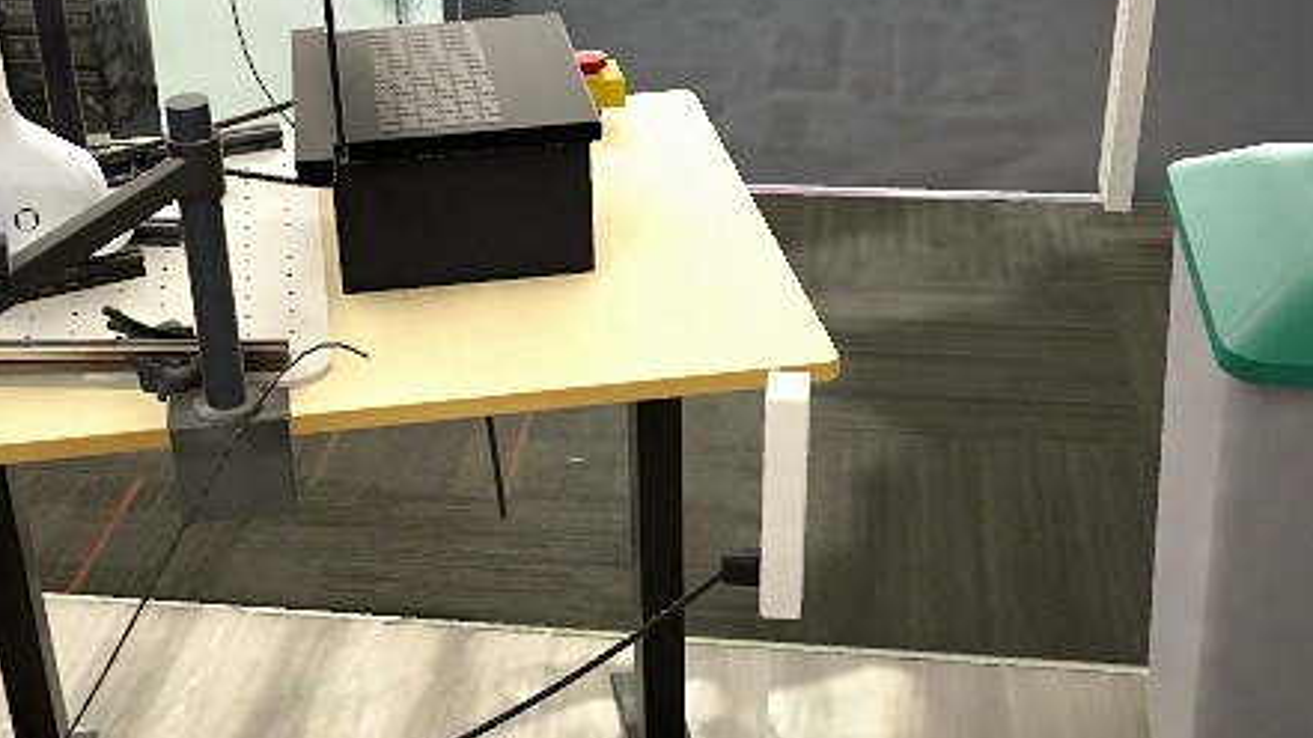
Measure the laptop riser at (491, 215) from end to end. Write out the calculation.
Physical size ~ 23.8 cm
Opposite edges: (336, 230), (592, 206)
Apparent size = sqrt((592 - 336)**2 + (230 - 206)**2) = 257 px
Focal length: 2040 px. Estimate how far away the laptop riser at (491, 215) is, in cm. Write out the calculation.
Distance from the camera = focal length * physical size / apparent size = 2040 * 23.8 / 257 = 188.9 cm
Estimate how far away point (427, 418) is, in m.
1.74
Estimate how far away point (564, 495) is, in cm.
328.3
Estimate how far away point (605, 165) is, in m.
2.16
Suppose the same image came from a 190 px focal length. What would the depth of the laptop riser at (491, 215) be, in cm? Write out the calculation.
Distance from the camera = focal length * physical size / apparent size = 190 * 23.8 / 257 = 17.6 cm
